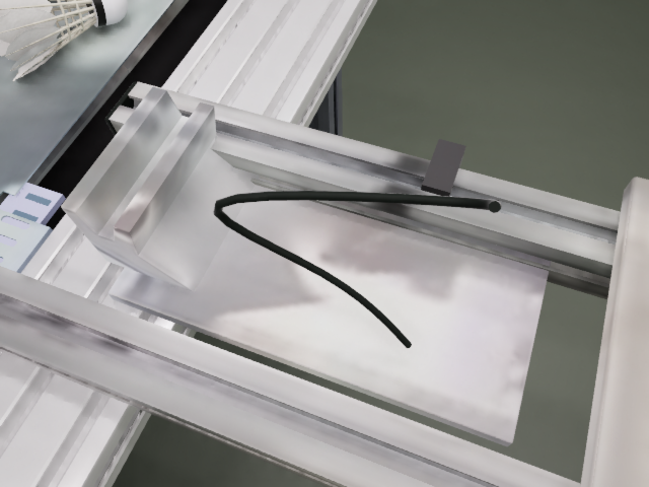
> depth from camera for point (299, 15)
[1] 0.379 meters
[2] 0.212 meters
[1]
> Quick one: point (0, 174) nearer the lens than point (553, 202)?
[1] No
[2] Yes
[1]
> Compare point (253, 83) with point (502, 230): which one is closer to the camera?
[1] point (502, 230)
[2] point (253, 83)
[1]
> Depth of point (270, 46) from the viewer?
[1] 0.222 meters
[2] 0.365 meters
[2]
> Distance between point (270, 46) and point (299, 15) please
[1] 0.035 meters
[2] 0.141 meters
[3] 0.018 meters
[4] 0.071 meters
[1]
> Depth of point (53, 472) from the viewer?
[1] 0.239 meters
[2] 0.467 meters
[1]
> how far is point (53, 472) from point (253, 83) in real life
[1] 0.799 meters
[2] 0.240 meters
[3] 0.358 meters
[4] 0.535 meters
[2]
